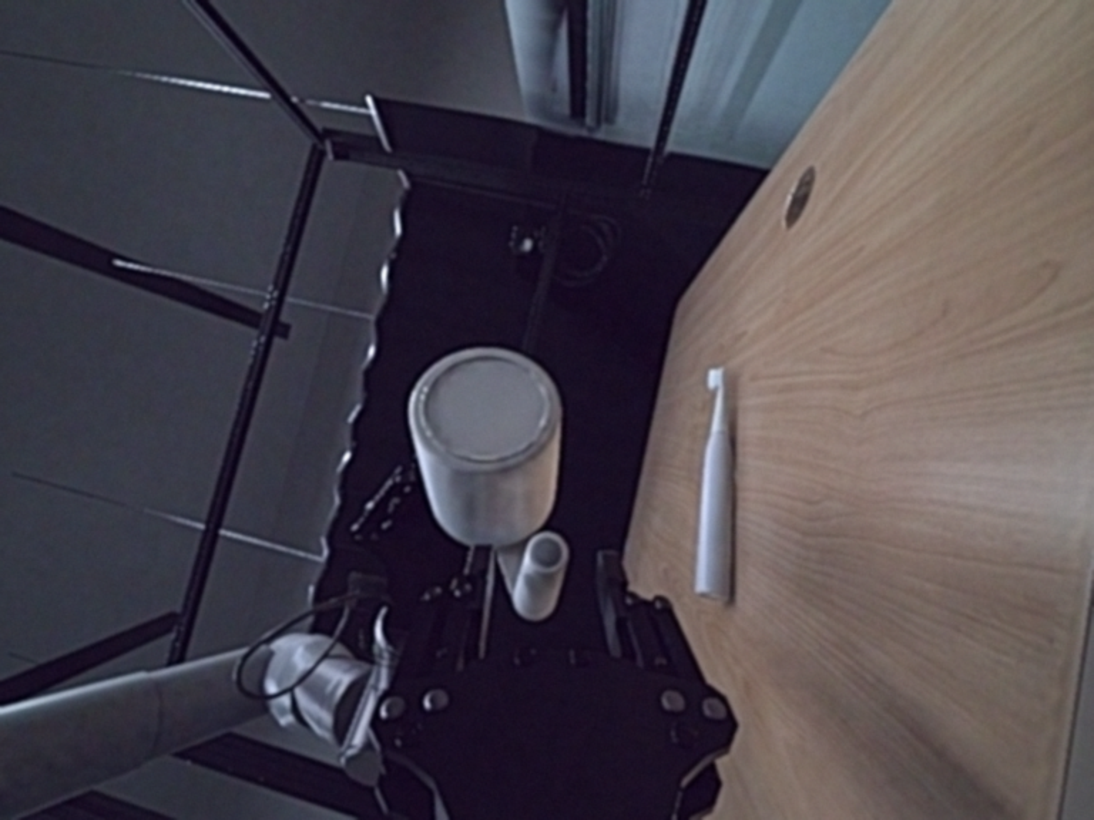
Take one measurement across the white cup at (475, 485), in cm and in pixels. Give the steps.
Physical span: about 6.4 cm
Opposite edges: (427, 488), (555, 482)
Span in pixels = sqrt((555 - 427)^2 + (488 - 482)^2) = 128 px
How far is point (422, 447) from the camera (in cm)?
17.3
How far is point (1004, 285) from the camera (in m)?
0.155
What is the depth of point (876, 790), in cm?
16.2
